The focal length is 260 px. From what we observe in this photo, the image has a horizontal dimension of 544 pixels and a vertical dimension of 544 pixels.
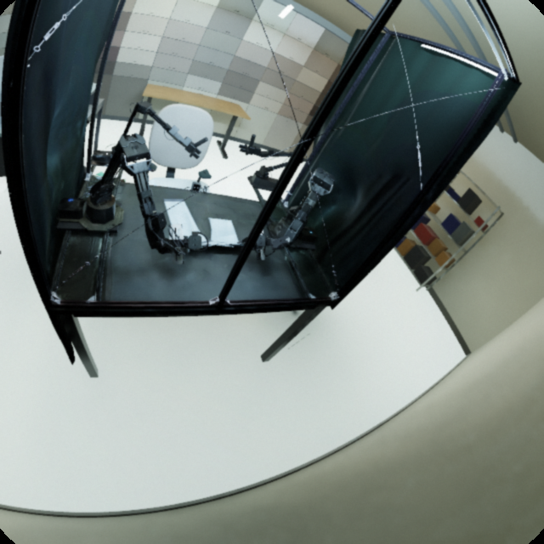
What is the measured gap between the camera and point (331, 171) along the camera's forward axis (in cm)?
131.0

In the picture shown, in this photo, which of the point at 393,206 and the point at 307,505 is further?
the point at 393,206

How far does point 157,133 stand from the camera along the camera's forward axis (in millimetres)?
1514

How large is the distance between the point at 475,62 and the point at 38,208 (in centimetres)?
155.3

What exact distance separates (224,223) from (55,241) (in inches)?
32.06

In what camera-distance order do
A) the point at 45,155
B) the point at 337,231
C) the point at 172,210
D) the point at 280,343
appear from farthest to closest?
the point at 280,343
the point at 337,231
the point at 172,210
the point at 45,155

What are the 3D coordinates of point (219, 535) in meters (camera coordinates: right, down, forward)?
(-0.150, 0.755, 0.448)

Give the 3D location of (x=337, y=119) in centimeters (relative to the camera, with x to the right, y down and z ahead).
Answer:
(36.1, -84.6, 122.7)

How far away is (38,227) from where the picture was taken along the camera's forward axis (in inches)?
19.42

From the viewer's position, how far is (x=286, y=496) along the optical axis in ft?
2.398

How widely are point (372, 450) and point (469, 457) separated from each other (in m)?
0.737

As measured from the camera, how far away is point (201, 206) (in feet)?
4.177

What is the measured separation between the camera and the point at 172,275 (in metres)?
0.920

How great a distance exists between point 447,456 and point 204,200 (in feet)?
4.921

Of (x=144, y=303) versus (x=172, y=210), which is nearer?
(x=144, y=303)

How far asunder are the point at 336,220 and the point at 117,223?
105.7 cm

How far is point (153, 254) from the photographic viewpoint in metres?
0.942

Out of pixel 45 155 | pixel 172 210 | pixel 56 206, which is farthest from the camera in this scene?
pixel 172 210

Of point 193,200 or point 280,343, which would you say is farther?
point 280,343

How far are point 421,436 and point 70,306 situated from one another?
1394 mm

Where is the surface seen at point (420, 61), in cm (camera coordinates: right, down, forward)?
(67.9, -96.3, 76.0)

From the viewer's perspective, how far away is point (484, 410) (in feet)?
1.958

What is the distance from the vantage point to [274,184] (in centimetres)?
168.8
